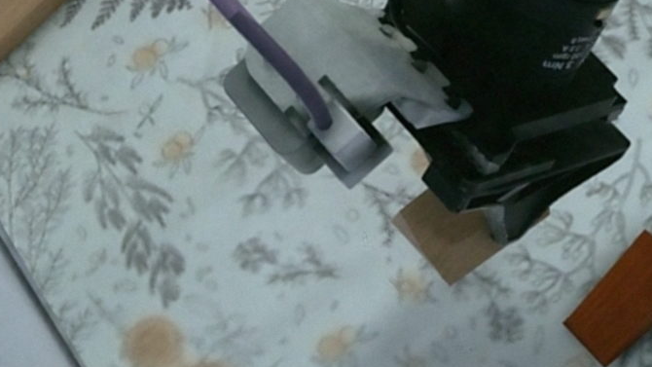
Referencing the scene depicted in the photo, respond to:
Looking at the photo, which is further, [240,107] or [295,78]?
[240,107]

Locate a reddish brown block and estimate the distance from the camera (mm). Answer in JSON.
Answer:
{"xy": [645, 287], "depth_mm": 731}

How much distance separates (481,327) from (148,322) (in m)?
0.163

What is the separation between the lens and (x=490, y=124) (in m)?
0.580

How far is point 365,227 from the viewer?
2.583ft

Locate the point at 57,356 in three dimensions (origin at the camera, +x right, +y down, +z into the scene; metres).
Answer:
(-0.126, 0.082, 0.766)

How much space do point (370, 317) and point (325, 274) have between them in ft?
0.107

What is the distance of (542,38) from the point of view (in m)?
0.582

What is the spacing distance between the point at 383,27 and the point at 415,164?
20.7cm

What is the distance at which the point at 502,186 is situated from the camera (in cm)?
59.8

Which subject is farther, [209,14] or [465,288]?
[209,14]

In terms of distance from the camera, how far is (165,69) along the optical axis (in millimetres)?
847

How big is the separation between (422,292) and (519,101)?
19.0 cm

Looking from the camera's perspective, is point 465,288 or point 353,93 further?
point 465,288

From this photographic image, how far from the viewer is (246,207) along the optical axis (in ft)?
2.638

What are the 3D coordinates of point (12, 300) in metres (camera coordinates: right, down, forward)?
(-0.143, 0.053, 0.742)

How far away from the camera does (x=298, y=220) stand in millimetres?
796

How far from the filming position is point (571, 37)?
1.917 ft
